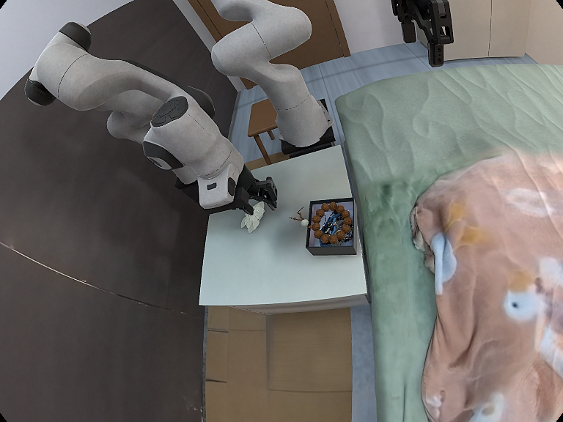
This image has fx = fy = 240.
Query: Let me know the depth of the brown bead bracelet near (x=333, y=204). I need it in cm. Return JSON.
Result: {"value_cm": 52.2}
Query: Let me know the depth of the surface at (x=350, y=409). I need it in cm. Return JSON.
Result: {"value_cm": 64.8}
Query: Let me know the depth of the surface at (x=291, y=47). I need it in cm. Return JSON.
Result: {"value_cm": 46.8}
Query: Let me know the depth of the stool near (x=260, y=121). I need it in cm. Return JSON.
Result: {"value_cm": 113.1}
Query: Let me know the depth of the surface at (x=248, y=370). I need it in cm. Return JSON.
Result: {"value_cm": 86.9}
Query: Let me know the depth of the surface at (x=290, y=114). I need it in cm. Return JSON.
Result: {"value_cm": 61.9}
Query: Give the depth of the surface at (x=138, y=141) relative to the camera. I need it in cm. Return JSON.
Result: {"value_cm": 67.0}
